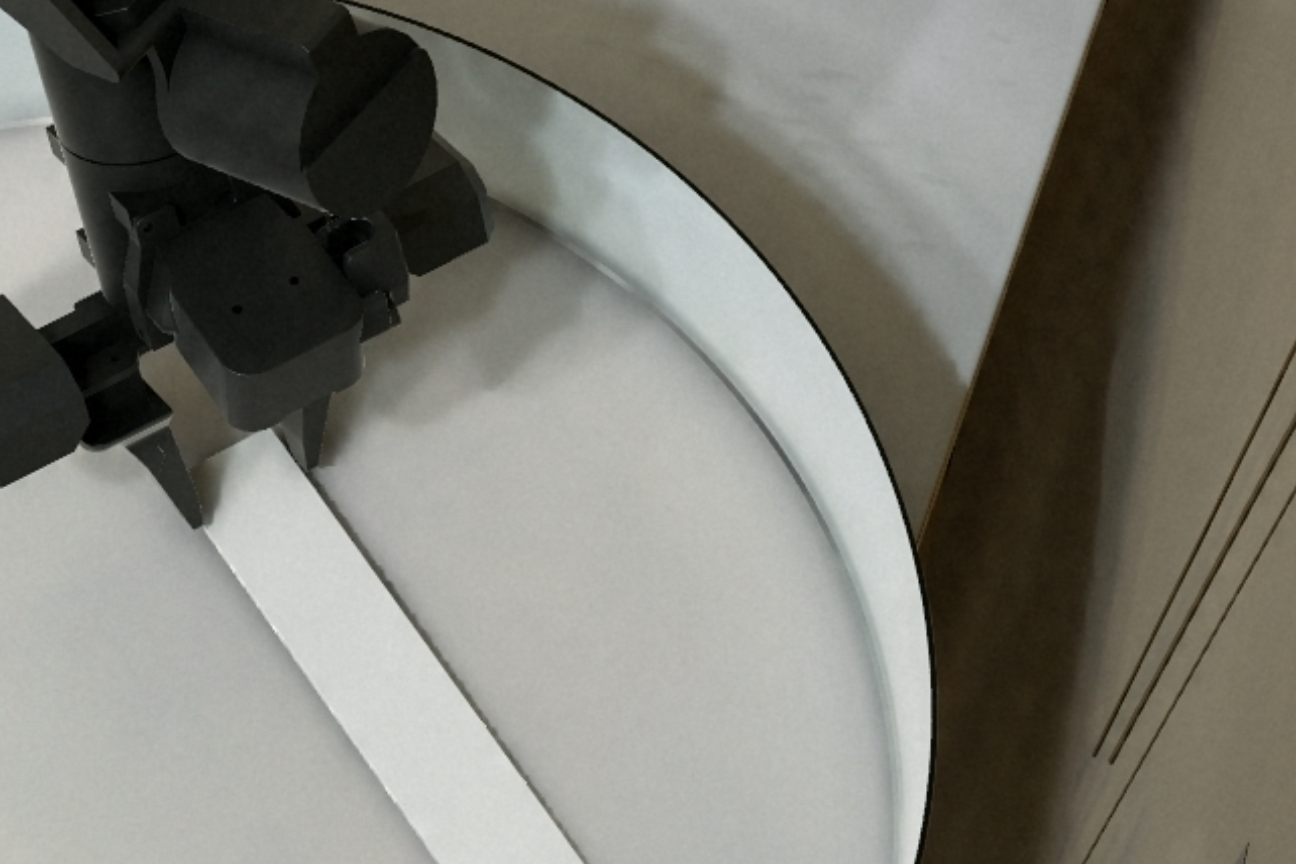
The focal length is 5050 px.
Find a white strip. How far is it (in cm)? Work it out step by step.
Pixel: (255, 509)
Endpoints: (349, 737), (444, 670)
Size in pixels = √((444 − 349)² + (737 − 670)²) = 116 px
Real size ≈ 3.8 cm
Distance from the camera = focal length × real size ÷ size in pixels = 5050 × 3.8 ÷ 116 = 165.4 cm
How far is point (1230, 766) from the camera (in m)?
1.247
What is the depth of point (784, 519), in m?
1.644
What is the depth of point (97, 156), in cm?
152.5
